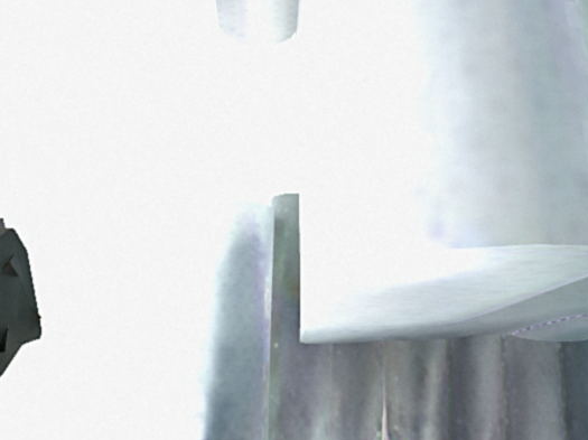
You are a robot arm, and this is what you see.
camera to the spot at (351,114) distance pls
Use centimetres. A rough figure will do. 11
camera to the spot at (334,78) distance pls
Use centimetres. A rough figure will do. 11
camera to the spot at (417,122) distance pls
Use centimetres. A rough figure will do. 9
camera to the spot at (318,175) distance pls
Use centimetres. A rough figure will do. 14
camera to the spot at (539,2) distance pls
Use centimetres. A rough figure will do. 10
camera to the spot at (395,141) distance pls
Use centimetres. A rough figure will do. 10
